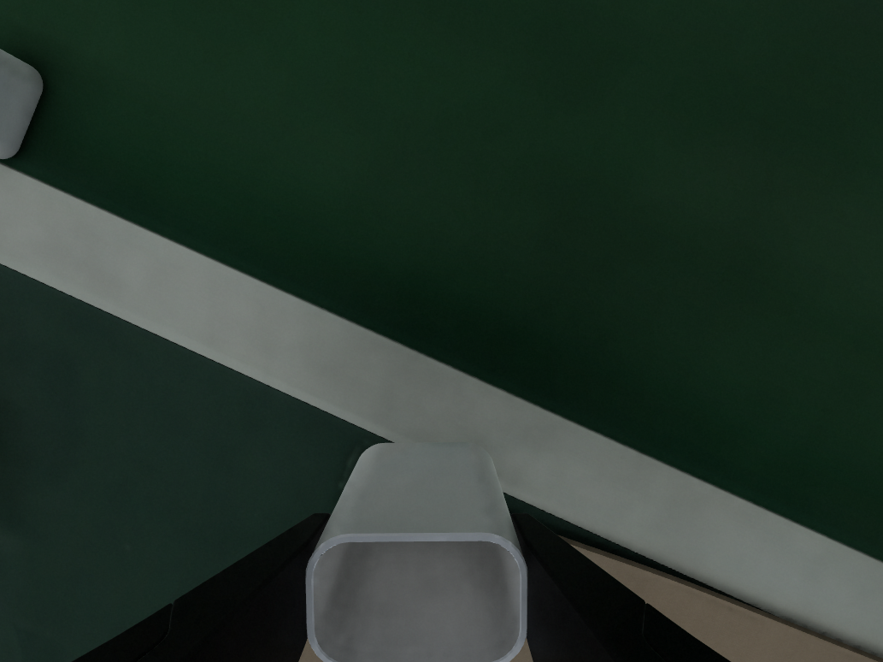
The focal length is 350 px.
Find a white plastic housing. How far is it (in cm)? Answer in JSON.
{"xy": [385, 560], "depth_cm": 9.4}
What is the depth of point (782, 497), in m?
0.150
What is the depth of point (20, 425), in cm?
15.6
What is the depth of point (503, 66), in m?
0.146
